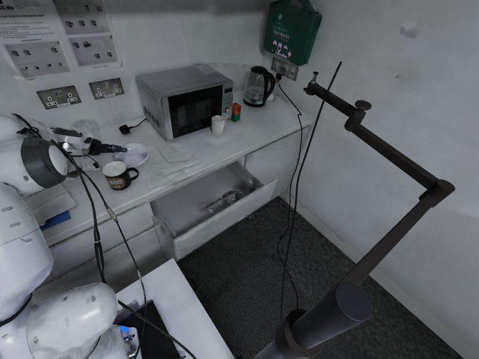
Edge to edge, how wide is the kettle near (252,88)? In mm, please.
194
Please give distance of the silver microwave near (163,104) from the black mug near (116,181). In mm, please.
411
